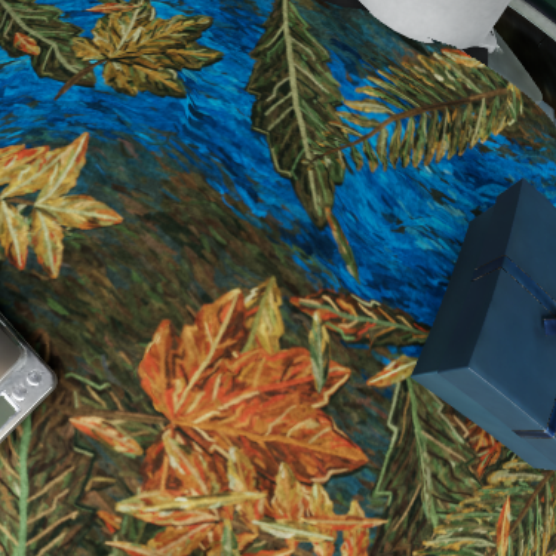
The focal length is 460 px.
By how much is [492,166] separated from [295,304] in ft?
0.75

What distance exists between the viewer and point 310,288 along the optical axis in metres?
0.31

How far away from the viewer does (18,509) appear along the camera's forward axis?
22.4 cm

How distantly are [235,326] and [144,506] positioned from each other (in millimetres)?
126

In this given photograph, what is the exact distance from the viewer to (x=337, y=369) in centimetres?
29.9

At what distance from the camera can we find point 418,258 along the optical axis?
1.113 feet

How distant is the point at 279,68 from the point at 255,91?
0.03 m

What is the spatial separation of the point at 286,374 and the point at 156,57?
0.27 metres

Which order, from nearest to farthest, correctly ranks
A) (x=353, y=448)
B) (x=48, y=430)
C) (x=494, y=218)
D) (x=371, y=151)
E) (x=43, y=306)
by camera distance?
(x=48, y=430)
(x=43, y=306)
(x=353, y=448)
(x=494, y=218)
(x=371, y=151)

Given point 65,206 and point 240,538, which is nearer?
point 240,538

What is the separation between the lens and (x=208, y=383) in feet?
0.91

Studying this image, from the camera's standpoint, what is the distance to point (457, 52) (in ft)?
1.23

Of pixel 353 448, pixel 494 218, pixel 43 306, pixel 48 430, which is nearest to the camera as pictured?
pixel 48 430

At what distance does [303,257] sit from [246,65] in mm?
169

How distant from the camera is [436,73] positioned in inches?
14.90

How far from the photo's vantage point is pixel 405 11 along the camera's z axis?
1.161 ft

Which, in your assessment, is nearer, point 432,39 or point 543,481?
point 543,481

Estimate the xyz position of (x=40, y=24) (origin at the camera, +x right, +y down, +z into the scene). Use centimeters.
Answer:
(-19.0, -23.5, 33.2)

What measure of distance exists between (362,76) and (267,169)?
4.93 inches

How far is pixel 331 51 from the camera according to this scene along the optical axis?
36.8 cm

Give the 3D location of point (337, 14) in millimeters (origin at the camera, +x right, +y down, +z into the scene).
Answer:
(66, -239, 377)

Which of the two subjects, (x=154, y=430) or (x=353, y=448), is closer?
(x=154, y=430)

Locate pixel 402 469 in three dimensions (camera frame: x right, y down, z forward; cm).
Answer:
(9.0, 12.5, 29.1)
